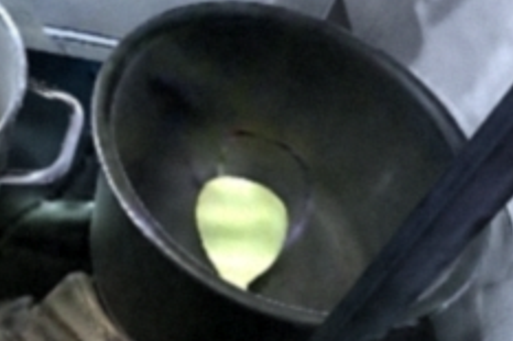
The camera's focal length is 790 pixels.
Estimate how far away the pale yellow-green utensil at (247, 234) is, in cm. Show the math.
Real span ≈ 6.8 cm
Edge pixels: (196, 209), (279, 250)
Span in pixels = √((279 - 196)² + (250 - 209)²) = 93 px
Depth = focal length × real span / span in pixels = 790 × 6.8 / 93 = 57.8 cm
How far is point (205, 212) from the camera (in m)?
0.58
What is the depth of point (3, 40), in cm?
48.3
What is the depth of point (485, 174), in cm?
22.2
